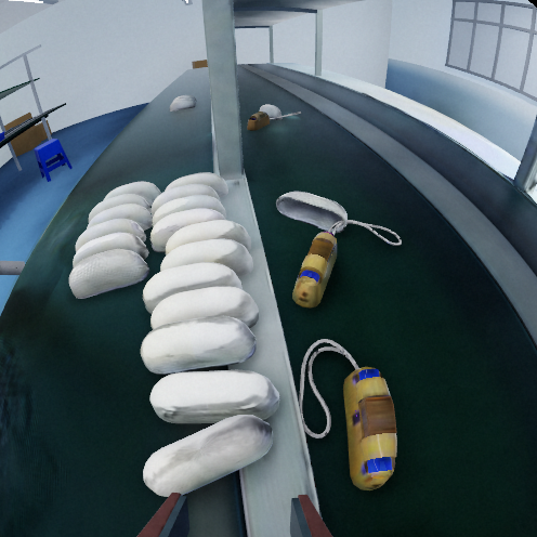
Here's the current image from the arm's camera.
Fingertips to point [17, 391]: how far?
My estimate: 25.8 cm.

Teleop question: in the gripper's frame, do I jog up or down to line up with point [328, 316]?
Go up.

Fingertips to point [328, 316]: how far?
My estimate: 19.9 cm.

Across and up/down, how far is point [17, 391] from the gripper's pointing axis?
It's 23.2 cm left and 2.6 cm up in the gripper's frame.

